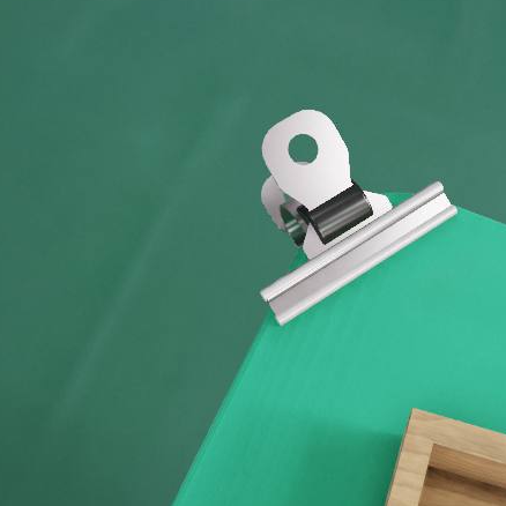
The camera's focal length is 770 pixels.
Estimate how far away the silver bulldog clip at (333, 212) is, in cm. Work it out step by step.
Actual size: about 6.0 cm
Opposite edges: (276, 123), (369, 268)
Size in the image = sqrt((369 - 276)^2 + (268 - 123)^2) = 172 px
Distance from the camera = focal length * actual size / size in the image = 770 * 6.0 / 172 = 26.9 cm
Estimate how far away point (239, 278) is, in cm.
102.8
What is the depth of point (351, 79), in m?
1.150
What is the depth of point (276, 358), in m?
0.263
